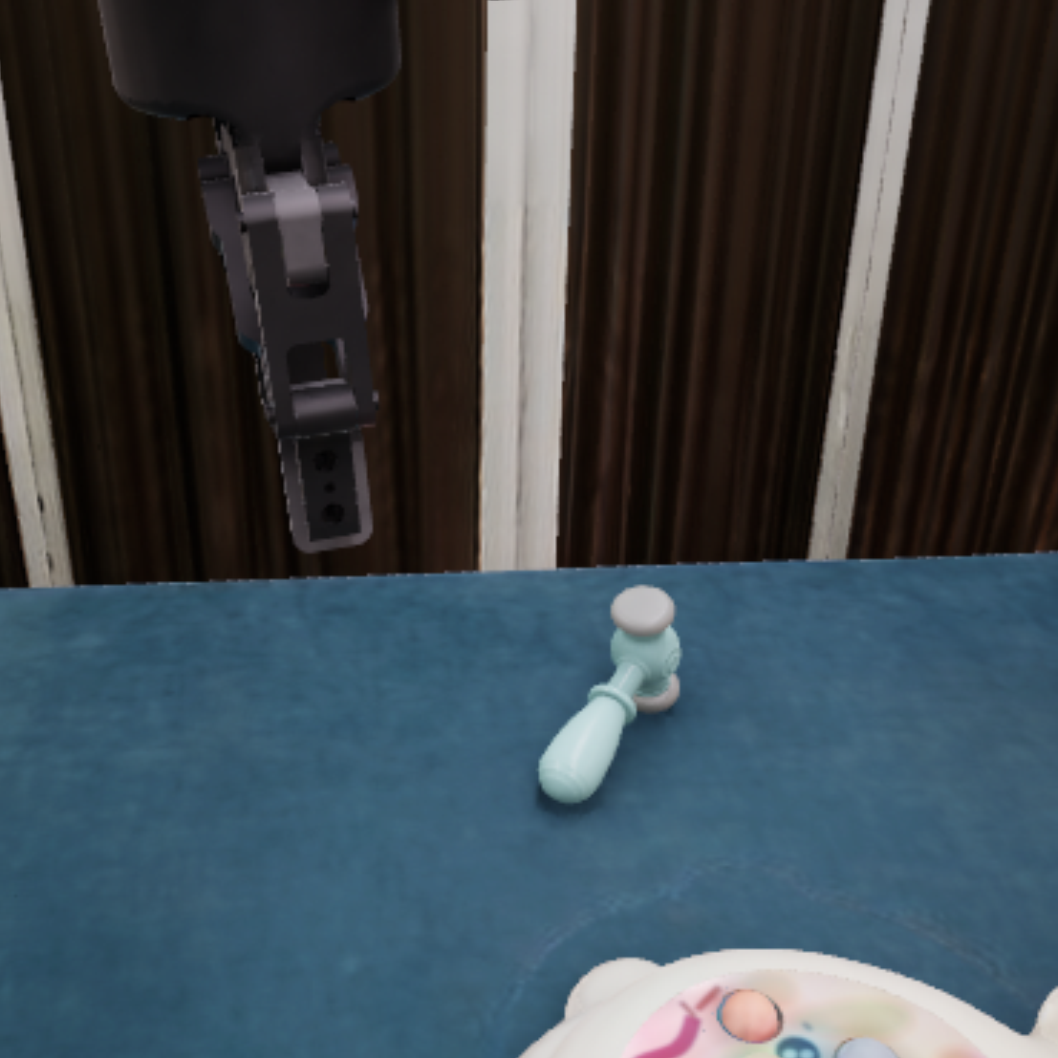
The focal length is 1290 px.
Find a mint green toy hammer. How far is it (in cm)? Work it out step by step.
Location: (637, 658)
Opposite edges: (574, 802), (670, 596)
Size in pixels = √((670 - 574)² + (802 - 596)²) = 227 px
Actual size ≈ 12.2 cm
Distance from the camera = focal length · actual size / size in pixels = 1290 · 12.2 / 227 = 69.3 cm
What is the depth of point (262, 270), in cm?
29.4
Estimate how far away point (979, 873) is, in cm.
61.9
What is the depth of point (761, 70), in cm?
115.5
